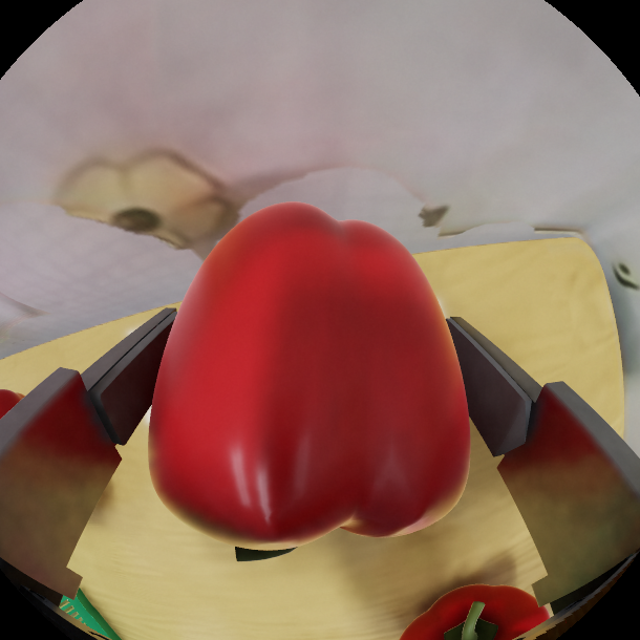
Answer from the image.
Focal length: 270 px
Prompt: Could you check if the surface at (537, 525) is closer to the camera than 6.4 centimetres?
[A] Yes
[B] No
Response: A

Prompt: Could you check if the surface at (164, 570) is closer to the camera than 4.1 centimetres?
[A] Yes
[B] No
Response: B

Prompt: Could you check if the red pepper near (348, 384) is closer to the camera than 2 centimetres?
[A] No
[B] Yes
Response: A

